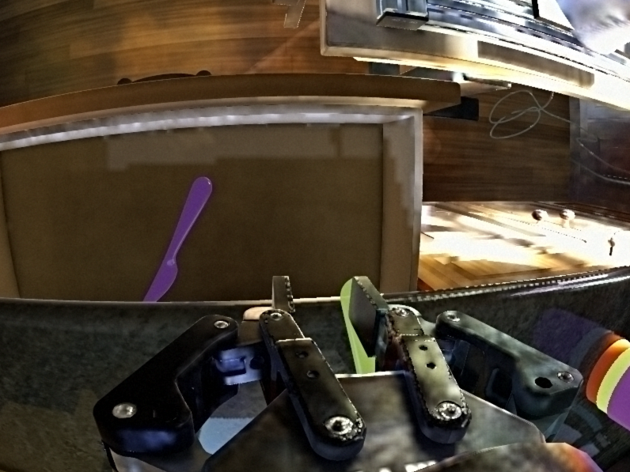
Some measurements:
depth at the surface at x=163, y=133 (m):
0.36
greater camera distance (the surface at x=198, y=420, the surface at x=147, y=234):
surface at x=147, y=234
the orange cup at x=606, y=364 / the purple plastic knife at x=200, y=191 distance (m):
0.46
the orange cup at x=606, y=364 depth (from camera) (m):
0.28
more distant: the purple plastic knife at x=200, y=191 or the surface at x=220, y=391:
purple plastic knife at x=200, y=191
